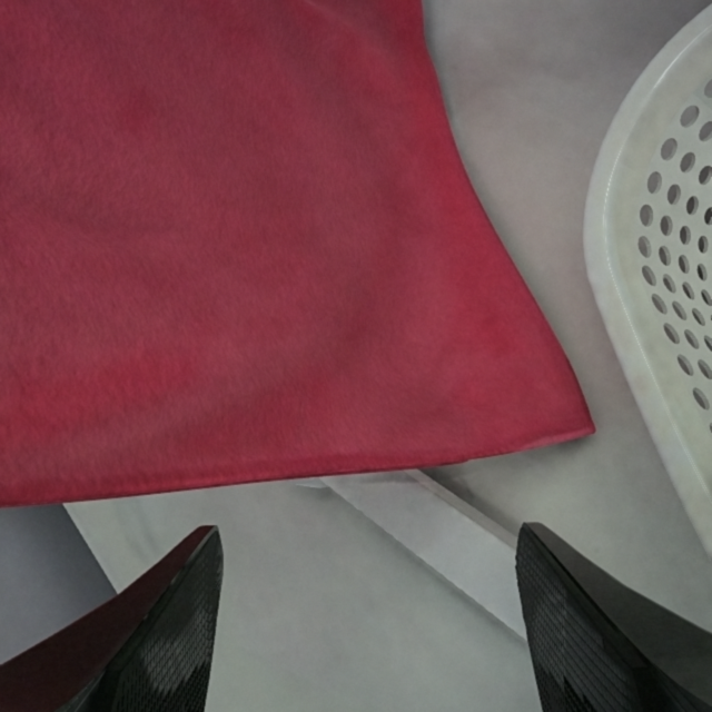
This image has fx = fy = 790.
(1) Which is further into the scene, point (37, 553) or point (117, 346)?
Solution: Point (37, 553)
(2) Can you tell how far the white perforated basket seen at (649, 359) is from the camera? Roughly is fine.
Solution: Approx. 10 inches
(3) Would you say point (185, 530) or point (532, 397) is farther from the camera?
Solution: Point (185, 530)
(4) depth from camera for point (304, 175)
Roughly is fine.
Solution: Approx. 14 inches
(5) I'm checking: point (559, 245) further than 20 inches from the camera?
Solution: Nope
